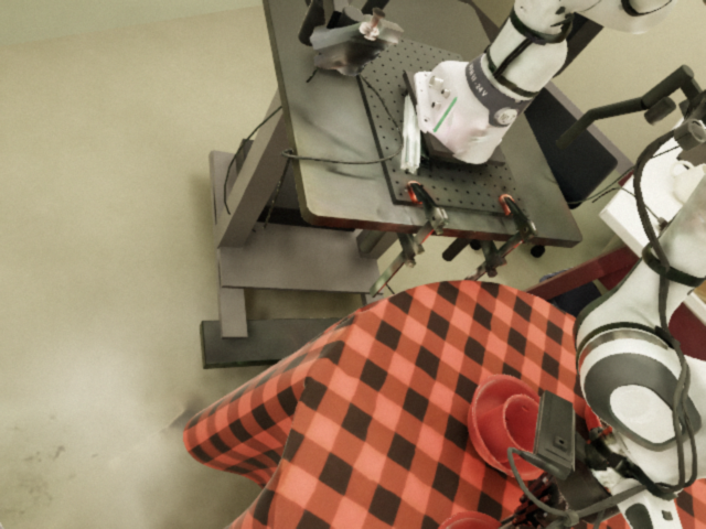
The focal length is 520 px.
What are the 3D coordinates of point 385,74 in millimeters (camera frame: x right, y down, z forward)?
(65, -379, 1039)

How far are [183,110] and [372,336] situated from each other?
4.701 ft

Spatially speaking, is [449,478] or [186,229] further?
[186,229]

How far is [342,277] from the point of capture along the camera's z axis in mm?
1694

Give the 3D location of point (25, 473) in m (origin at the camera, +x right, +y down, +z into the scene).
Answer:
(-0.736, 0.470, 1.174)

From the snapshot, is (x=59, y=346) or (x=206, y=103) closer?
(x=59, y=346)

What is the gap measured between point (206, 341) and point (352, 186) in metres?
0.775

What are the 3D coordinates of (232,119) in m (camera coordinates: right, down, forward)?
(-0.465, -0.558, 2.009)

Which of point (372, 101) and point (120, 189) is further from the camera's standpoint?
point (120, 189)

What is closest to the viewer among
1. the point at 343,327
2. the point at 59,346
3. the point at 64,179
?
the point at 343,327

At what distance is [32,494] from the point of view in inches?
45.67

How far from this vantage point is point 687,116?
0.468m

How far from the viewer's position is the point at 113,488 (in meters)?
1.231

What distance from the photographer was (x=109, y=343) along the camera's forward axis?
4.575ft

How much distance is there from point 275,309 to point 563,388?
3.102 ft

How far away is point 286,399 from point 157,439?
2.270 feet

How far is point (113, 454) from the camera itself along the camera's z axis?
126.6cm

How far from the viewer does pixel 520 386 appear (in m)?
0.866

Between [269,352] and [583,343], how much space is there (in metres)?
1.041

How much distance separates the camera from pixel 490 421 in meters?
0.805

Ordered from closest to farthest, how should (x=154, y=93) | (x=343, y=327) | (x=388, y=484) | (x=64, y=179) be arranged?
1. (x=388, y=484)
2. (x=343, y=327)
3. (x=64, y=179)
4. (x=154, y=93)

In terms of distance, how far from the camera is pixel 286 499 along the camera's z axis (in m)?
0.665

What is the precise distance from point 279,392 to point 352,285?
891mm
